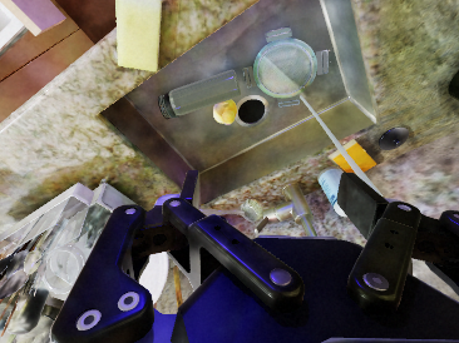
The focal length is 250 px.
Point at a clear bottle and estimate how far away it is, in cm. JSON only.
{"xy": [223, 85], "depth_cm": 59.5}
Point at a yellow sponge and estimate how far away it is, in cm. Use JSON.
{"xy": [144, 35], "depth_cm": 40.9}
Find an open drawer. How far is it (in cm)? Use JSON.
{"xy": [6, 19], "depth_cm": 50.5}
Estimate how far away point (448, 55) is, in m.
0.488
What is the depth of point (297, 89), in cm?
62.7
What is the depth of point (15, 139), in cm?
53.9
